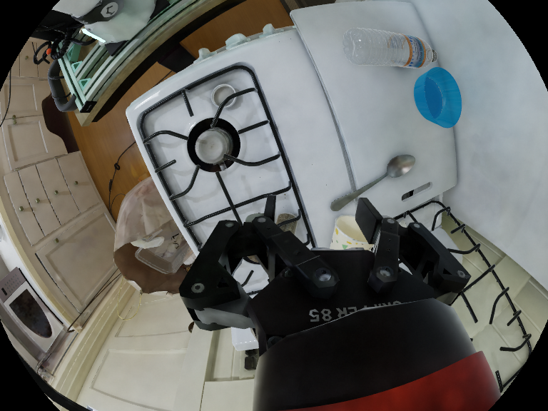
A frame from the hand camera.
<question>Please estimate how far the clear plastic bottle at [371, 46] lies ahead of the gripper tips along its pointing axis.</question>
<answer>Roughly 0.144 m ahead of the tips.</answer>
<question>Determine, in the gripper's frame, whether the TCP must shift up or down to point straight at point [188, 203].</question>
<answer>You'd move down.</answer>
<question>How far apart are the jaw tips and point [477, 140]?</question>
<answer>The fingertips are 0.416 m from point [477, 140].</answer>
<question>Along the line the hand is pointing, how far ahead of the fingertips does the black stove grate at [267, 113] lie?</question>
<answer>0.194 m along the approach axis.</answer>
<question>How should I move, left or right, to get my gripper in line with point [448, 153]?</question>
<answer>right</answer>
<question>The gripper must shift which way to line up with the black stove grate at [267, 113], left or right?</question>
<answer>Left, that's it.</answer>
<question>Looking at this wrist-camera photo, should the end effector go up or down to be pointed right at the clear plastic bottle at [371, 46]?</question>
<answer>Needs to go up.</answer>
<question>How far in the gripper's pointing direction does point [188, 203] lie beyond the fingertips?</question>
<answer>0.190 m forward.</answer>
